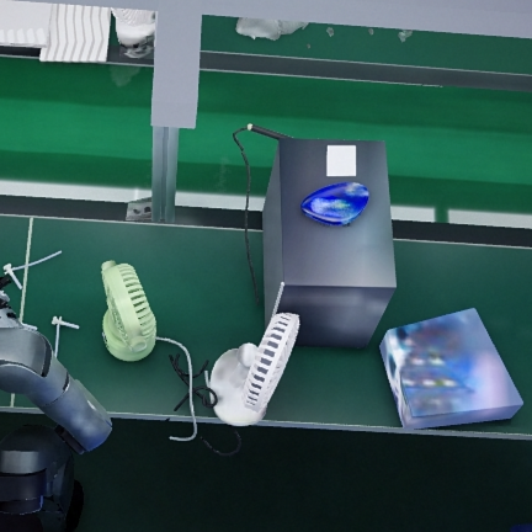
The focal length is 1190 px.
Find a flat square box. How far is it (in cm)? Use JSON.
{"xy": [455, 374], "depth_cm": 196.2}
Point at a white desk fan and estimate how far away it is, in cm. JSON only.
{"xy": [237, 368], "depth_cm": 194.7}
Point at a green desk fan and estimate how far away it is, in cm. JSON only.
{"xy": [123, 303], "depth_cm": 183.3}
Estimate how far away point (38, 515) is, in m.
2.41
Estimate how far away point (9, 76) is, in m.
2.24
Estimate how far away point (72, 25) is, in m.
2.30
